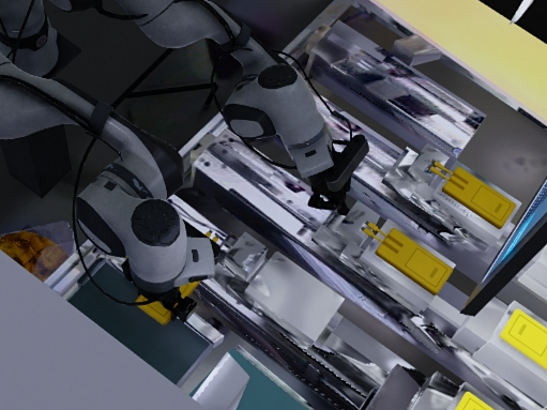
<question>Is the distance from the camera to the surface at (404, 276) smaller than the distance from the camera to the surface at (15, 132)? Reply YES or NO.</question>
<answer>NO.</answer>
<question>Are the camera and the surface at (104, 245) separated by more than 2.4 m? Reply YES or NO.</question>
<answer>NO.</answer>
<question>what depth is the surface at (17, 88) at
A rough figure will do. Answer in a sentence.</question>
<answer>The range from the camera to the surface at (17, 88) is 1.2 m.</answer>
